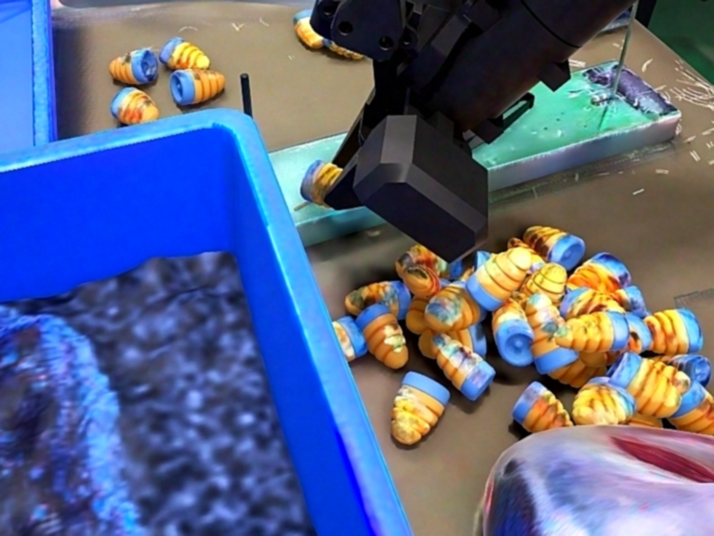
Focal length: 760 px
Tell me the distance from the viewpoint to the spot at pixel 420,497. Reply in plain English.
Approximately 0.375 meters.
The spot at pixel 194,510 is how far from the camera? Reply in plain English.
I'd estimate 0.327 meters.
Can you see whether the blue bin at 178,180 or the spot at pixel 399,234 is farther from the camera? Reply in plain English.
It's the spot at pixel 399,234.
nearer the camera? the spot at pixel 600,325 or the spot at pixel 356,292
Reply in plain English.
The spot at pixel 600,325, I think.
Which of the spot at pixel 495,437 or the spot at pixel 203,73 is the shorter distance from the camera? Reply in plain English.
Pretty sure it's the spot at pixel 495,437.
Estimate the distance that separates the spot at pixel 600,325 and the blue bin at 178,180. Reply in plain English.
0.223 meters
